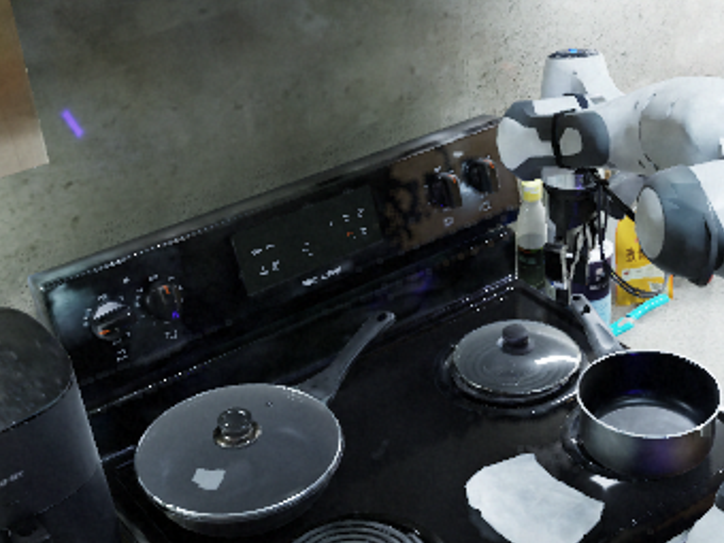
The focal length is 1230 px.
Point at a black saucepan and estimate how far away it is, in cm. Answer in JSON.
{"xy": [629, 418], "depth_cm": 172.8}
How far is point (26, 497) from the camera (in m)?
1.454
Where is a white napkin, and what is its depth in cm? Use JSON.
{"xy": [524, 505], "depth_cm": 160.3}
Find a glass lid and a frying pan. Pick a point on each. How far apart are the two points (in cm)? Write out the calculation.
Glass lid: at (175, 465), depth ~ 156.0 cm
Frying pan: at (258, 527), depth ~ 152.7 cm
Offset in the image plane ~ 13.2 cm
Depth offset = 156.0 - 152.7 = 3.3 cm
Straight-line distance = sqrt(offset in the image plane**2 + depth offset**2) = sqrt(13.2**2 + 3.3**2) = 13.6 cm
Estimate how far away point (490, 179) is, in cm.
188.9
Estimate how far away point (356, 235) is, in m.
1.814
